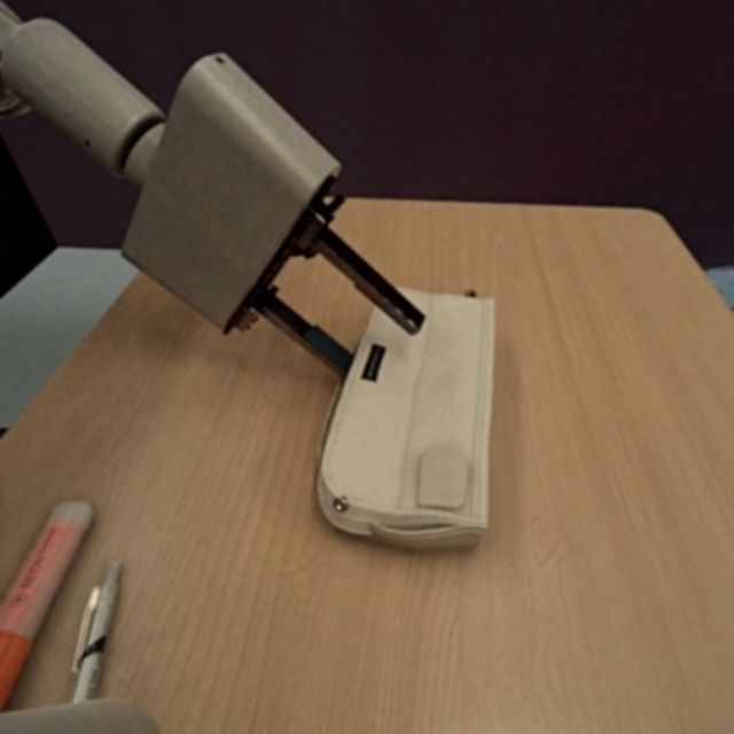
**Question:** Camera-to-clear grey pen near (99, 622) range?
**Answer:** 24.6 cm

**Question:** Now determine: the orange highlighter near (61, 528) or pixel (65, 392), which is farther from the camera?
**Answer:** pixel (65, 392)

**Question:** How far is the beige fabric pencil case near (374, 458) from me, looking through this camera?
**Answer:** 28.4 cm

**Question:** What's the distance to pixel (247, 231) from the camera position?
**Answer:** 29.3 cm

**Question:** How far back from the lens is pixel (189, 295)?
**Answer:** 34.2 cm

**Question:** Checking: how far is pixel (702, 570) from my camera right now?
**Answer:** 27.3 cm

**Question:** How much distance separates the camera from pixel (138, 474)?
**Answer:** 32.3 cm

